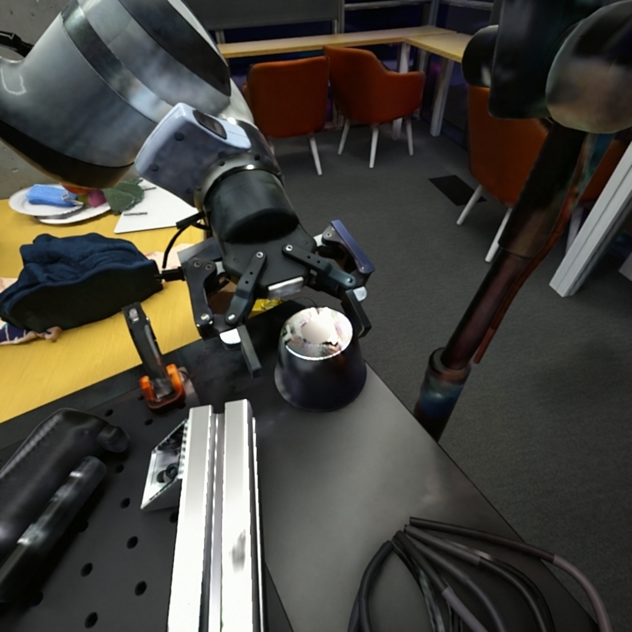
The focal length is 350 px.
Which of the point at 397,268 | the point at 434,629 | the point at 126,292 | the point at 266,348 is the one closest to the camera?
the point at 434,629

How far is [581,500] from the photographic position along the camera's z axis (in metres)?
1.031

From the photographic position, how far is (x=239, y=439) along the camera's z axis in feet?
0.682

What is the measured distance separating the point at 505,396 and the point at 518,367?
0.161 m

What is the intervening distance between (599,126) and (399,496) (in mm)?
218

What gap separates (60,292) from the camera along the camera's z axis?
0.537 m

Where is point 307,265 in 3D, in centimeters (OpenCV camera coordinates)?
(-0.7, -4.2, 28.6)

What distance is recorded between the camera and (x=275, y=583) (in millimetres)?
199

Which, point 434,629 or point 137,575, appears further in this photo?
point 137,575

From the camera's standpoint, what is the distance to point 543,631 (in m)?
0.166

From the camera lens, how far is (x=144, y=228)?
81.5 centimetres

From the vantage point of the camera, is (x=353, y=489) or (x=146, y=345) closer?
(x=353, y=489)

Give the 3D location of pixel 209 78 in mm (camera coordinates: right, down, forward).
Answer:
(-88, -196, 284)

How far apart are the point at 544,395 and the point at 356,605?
1.381 m

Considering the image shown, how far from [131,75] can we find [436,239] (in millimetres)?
1959

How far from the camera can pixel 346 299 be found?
289mm

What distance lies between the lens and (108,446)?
0.756 ft
